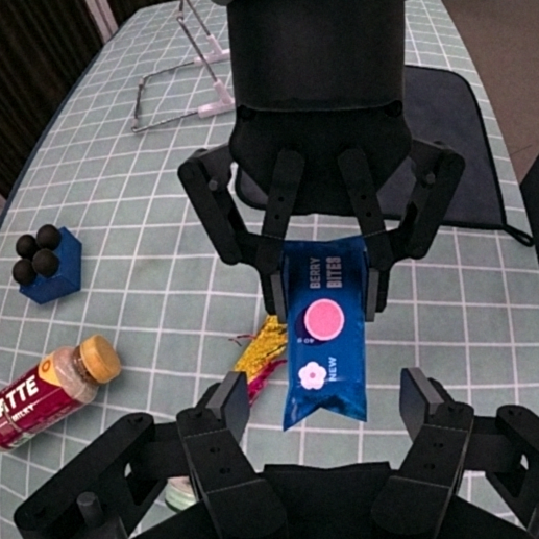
> Sideways move to line up with the toy block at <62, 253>, please. In centimeters, please.
26 cm left
> left or right to line up w/ the spot at <353, 427>?
Right
> how to center the jaws on the wire rack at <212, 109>? left or right, up or down, how much
In centimeters, please.
14 cm left / 23 cm up
> What's the remaining forward stroke to the wire rack (centimeters)?
31 cm
> To get my fingers lined up with the red coffee bottle at <3, 432>, which way and how far do I move sideways (centimeters)?
29 cm left
> How far does the blue snack packet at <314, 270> sit from the gripper fingertips (centimeters)?
9 cm
> From the fingertips, how far forward (along the gripper axis) is the red coffee bottle at <3, 432> (centimeters)?
7 cm
